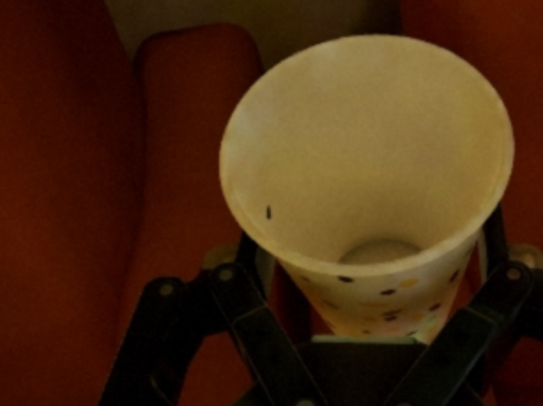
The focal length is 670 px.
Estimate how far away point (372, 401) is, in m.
0.175
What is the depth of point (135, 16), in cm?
46.5
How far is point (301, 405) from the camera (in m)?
0.169
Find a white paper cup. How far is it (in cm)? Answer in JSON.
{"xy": [367, 210], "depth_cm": 28.9}
